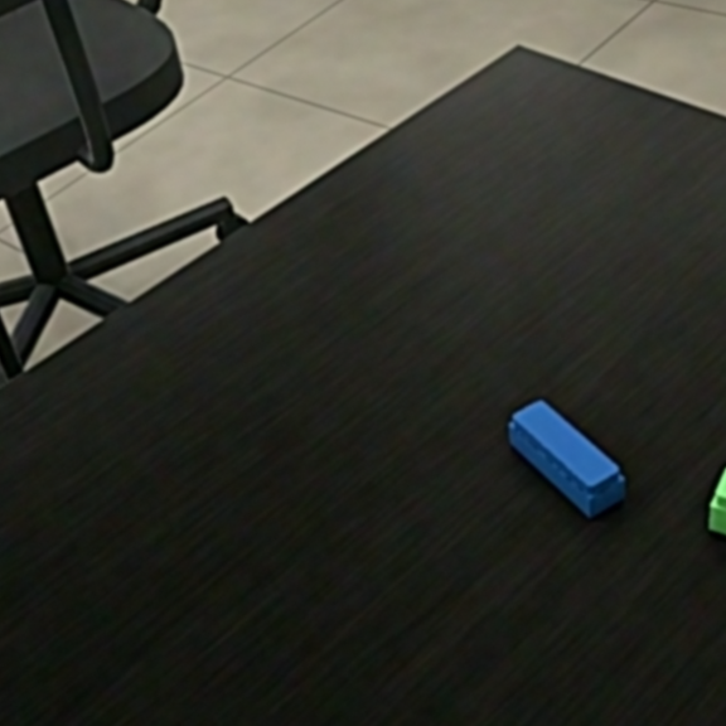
**Question:** If you measured straight from pixel [15, 455] to the blue toy brick at pixel [556, 453] with a ruler, what would you get?
A: 268mm
B: 177mm
**Answer:** A

**Question:** Report the depth value at pixel [15, 455].
A: 303mm
B: 213mm
C: 610mm
D: 430mm
**Answer:** C

**Question:** I'm trying to tell which is farther from the camera, pixel [340, 204] or pixel [611, 606].
A: pixel [340, 204]
B: pixel [611, 606]
**Answer:** A

